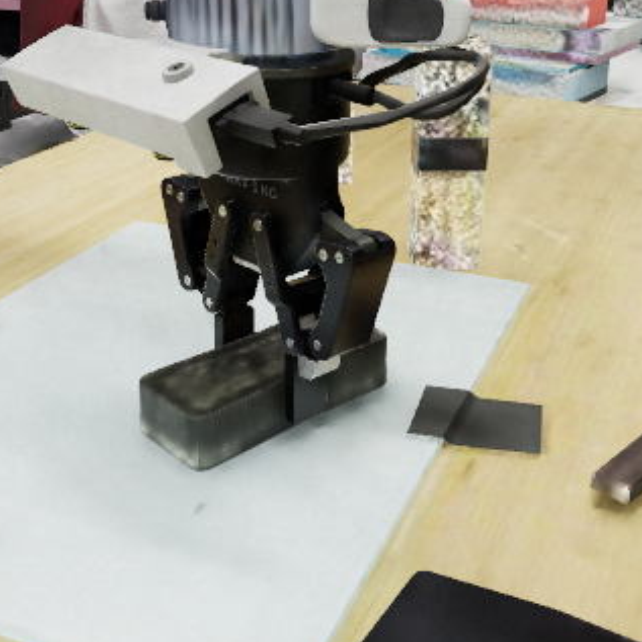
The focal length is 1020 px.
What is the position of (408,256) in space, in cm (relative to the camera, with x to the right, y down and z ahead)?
(6.1, -4.7, 72.6)

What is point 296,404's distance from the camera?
1.610 feet

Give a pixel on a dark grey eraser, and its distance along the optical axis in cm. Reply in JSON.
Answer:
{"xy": [244, 379], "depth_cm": 49.0}

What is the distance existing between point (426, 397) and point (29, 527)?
0.208 metres

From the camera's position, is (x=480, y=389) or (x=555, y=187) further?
(x=555, y=187)

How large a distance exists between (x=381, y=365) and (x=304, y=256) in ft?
0.323

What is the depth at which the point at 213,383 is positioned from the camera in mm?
486

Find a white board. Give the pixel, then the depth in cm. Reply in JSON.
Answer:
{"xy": [256, 618], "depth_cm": 38.8}

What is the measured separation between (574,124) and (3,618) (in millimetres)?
849

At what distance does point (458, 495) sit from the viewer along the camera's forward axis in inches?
18.39

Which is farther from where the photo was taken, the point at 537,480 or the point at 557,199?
the point at 557,199

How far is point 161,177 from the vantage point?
89.0 cm

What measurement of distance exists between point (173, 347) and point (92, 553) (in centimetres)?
18.3

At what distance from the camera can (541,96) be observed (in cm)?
129.5

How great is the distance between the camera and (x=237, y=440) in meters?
0.478

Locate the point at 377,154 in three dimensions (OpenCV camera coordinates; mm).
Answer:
(54, -158, 961)

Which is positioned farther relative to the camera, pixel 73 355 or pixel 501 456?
pixel 73 355

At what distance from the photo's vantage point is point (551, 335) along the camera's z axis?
61.5 centimetres

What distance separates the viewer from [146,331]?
602 mm
